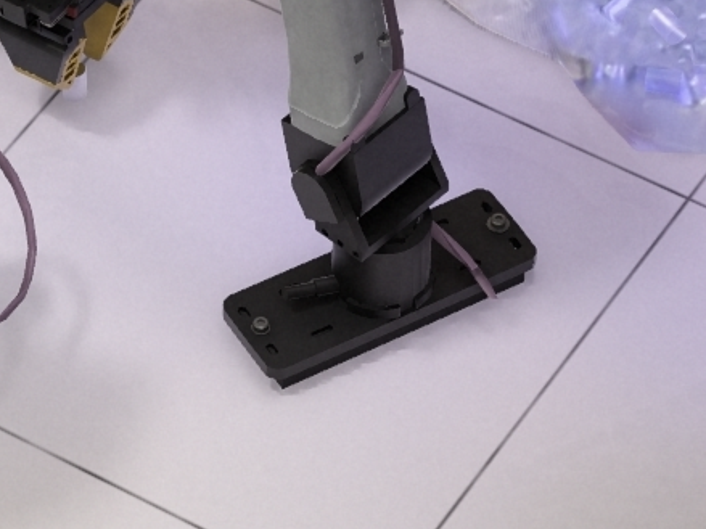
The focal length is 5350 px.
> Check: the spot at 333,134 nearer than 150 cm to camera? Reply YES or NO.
NO
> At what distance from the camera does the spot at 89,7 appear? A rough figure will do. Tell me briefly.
344 cm or so.
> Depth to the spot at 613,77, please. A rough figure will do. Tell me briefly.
Somewhere near 354 cm.
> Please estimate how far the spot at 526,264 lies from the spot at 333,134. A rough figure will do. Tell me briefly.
Estimated: 20 cm.
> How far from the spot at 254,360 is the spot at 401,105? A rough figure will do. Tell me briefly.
approx 20 cm
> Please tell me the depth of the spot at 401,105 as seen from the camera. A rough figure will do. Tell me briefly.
Roughly 330 cm from the viewpoint.
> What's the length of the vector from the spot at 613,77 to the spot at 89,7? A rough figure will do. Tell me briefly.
36 cm
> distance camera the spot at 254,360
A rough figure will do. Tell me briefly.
About 337 cm from the camera.
